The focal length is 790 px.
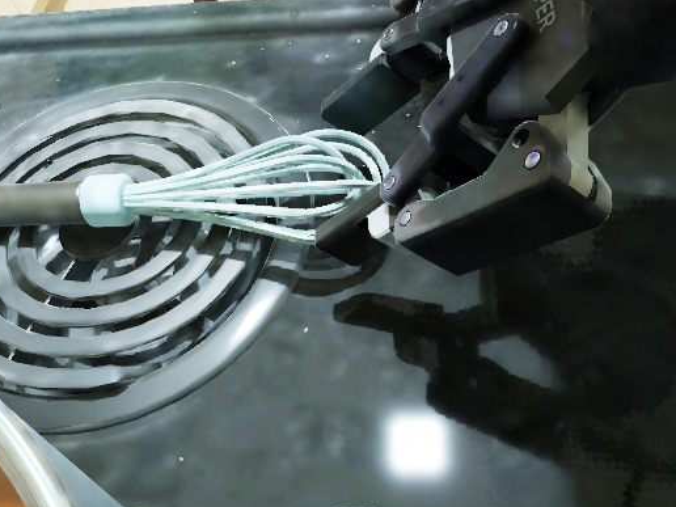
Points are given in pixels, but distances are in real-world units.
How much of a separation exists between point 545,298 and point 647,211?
0.183 feet

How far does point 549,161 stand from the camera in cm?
20.2

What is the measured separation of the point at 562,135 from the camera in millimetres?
214

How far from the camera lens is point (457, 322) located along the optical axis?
0.29 m

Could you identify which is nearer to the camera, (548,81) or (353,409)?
(548,81)

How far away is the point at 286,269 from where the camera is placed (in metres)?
0.32

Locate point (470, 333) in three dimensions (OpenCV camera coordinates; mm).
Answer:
(49, 29, 291)

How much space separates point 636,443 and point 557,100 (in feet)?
0.39

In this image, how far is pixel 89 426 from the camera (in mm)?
292

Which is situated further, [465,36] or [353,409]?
[353,409]

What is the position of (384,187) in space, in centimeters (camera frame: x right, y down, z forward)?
(1.5, -2.1, 25.6)

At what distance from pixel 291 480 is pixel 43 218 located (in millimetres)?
150

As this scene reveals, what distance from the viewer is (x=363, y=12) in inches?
15.53

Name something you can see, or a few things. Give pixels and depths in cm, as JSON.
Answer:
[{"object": "whisk", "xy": [49, 206], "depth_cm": 32.1}]

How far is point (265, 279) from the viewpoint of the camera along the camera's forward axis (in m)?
0.32

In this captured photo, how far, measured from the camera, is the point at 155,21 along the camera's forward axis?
41.7 cm

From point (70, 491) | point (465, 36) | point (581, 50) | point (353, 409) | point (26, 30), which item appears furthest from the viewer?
point (26, 30)

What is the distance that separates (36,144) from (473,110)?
226 mm
